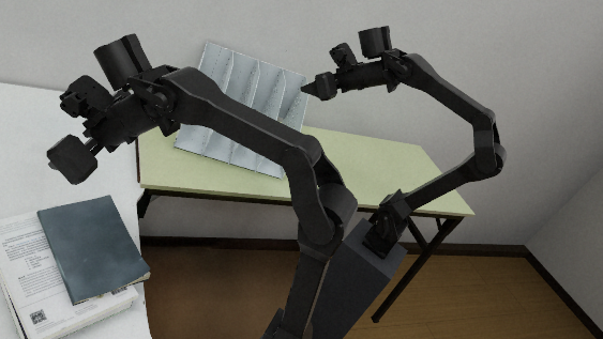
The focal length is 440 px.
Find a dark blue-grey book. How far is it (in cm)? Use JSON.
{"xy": [90, 262], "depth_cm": 81.4}
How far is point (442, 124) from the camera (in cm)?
189.2
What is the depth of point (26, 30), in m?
1.194
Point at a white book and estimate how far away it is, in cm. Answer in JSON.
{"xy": [35, 273], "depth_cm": 77.3}
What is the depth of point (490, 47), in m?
1.689
